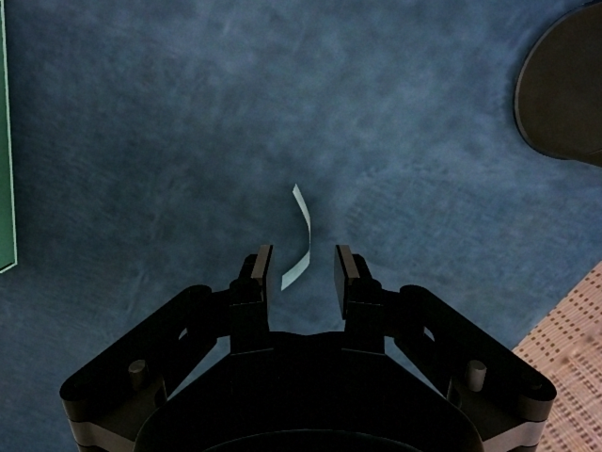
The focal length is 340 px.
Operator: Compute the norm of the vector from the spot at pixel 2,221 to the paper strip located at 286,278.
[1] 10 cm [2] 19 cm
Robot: 2
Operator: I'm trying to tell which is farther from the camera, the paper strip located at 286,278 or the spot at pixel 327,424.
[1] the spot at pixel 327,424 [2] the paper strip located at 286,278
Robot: 2
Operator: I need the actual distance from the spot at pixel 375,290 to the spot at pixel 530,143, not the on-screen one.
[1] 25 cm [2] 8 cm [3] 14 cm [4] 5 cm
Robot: 3
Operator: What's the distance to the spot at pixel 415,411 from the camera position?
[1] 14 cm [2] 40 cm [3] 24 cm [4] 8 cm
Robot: 4
